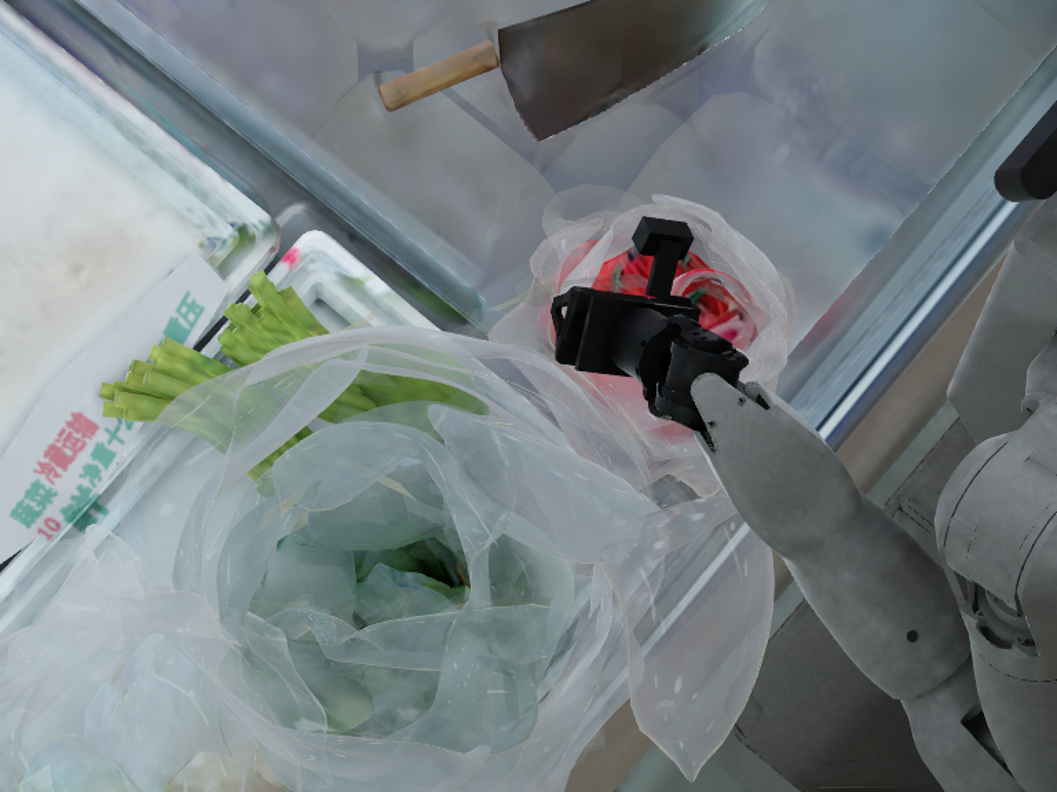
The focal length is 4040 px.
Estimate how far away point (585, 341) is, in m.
3.382
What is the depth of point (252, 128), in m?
3.757
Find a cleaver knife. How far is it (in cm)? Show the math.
Pixel: (556, 88)
Opposite edges: (557, 11), (603, 111)
Span in pixels = √((603 - 557)² + (111 - 11)²) = 110 px
Real span ≈ 10.8 cm
Distance = focal length × real span / span in pixels = 4040 × 10.8 / 110 = 396.7 cm
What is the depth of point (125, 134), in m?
3.743
